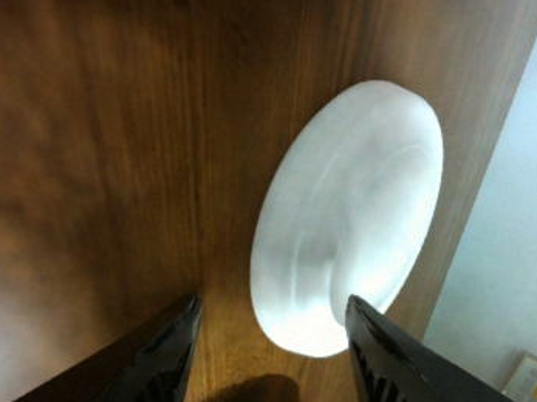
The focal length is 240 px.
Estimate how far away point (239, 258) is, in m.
0.110
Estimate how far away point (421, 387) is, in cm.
5.0
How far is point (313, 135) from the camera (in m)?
0.105
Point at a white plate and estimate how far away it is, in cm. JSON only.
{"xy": [348, 166], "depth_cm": 10.3}
